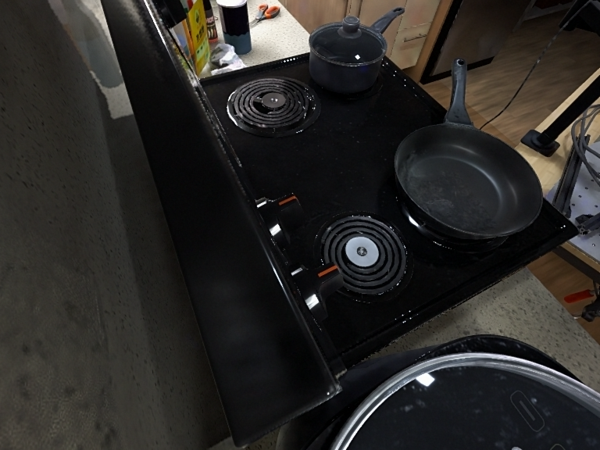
Question: I'm wondering how far the black frying pan located at (x=469, y=193) is from the dark saucepan located at (x=355, y=77).
a) 136.5 cm
b) 71.5 cm
c) 37.5 cm
Answer: c)

Question: What distance is there between the orange handled scissors located at (x=264, y=16) and the spot at (x=555, y=193)?
a) 23.3 cm
b) 64.4 cm
c) 106.9 cm
d) 38.8 cm
Answer: c)

Question: Compare the spot at (x=308, y=421) with the orange handled scissors located at (x=264, y=16): which one is closer to the camera?
a) the spot at (x=308, y=421)
b) the orange handled scissors located at (x=264, y=16)
Answer: a)

